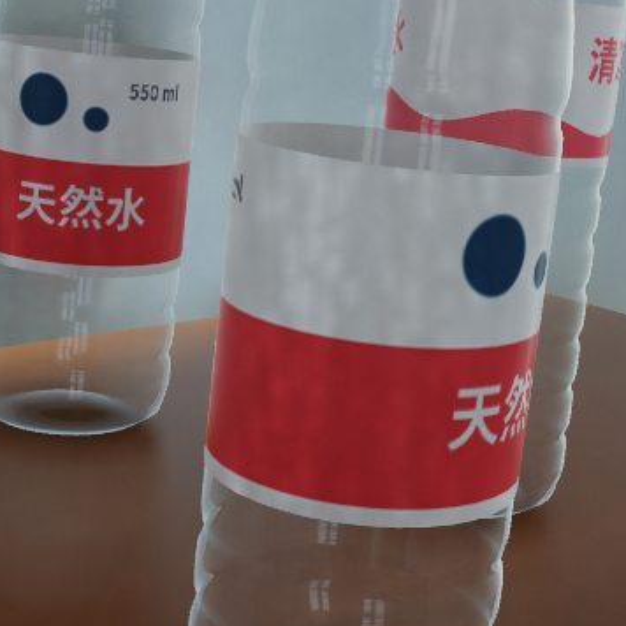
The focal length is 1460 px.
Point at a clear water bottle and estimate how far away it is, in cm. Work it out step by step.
Location: (368, 46)
Edge pixels: (228, 204), (551, 242)
Span in the image = sqrt((551 - 228)^2 + (242 - 204)^2) = 325 px
Physical span ≈ 6.1 cm
Depth = focal length * physical span / span in the image = 1460 * 6.1 / 325 = 27.4 cm
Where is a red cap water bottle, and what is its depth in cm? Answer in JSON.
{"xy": [53, 271], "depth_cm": 43.2}
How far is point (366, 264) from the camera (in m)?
0.26
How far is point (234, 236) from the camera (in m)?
0.28
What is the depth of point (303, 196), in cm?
26.0
